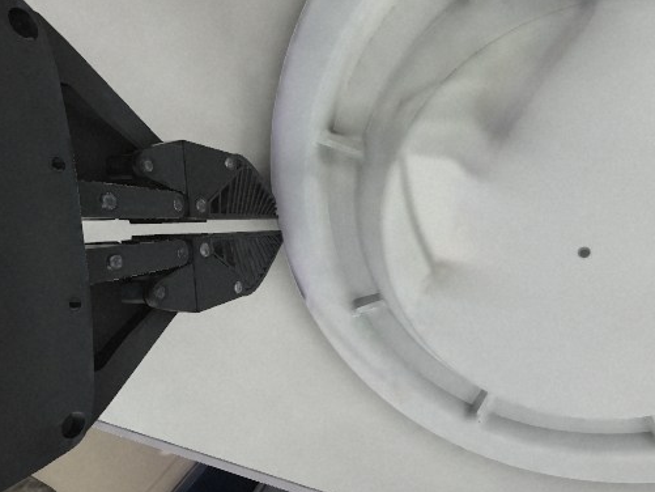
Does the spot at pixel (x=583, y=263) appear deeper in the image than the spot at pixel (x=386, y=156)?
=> no
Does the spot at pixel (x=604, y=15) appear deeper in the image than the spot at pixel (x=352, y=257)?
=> no
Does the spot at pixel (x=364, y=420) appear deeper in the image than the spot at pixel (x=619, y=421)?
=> yes
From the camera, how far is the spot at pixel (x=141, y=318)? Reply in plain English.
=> The depth at the spot at pixel (x=141, y=318) is 12.2 centimeters.
